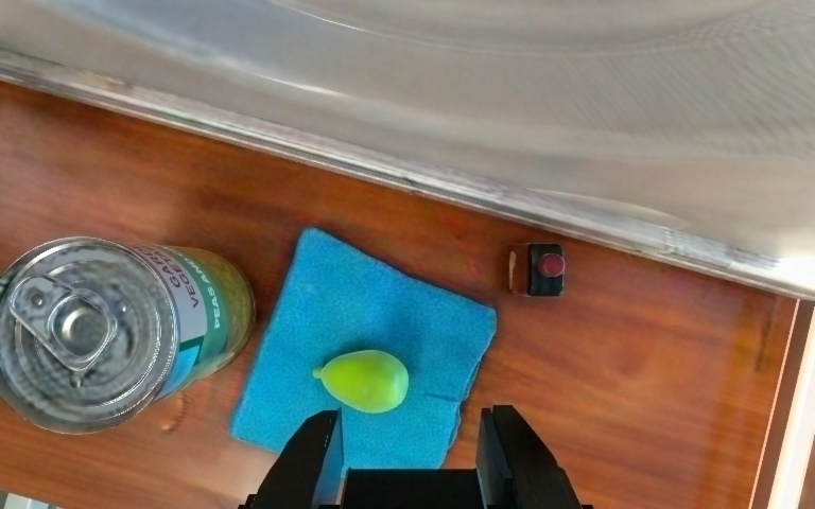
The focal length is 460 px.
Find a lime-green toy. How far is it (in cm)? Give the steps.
Pixel: (377, 382)
Edge pixels: (322, 381), (408, 381)
Size in pixels = 408 - 322 = 86 px
True size: about 3.9 cm
Depth = focal length * true size / size in pixels = 460 * 3.9 / 86 = 20.9 cm
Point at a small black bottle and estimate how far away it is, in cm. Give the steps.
Pixel: (527, 253)
Edge pixels: (535, 243), (535, 296)
Size in pixels = 296 - 243 = 53 px
True size: about 2.3 cm
Depth = focal length * true size / size in pixels = 460 * 2.3 / 53 = 20.0 cm
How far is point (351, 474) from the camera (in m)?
0.09
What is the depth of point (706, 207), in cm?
14.9
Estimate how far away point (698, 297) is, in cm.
23.3
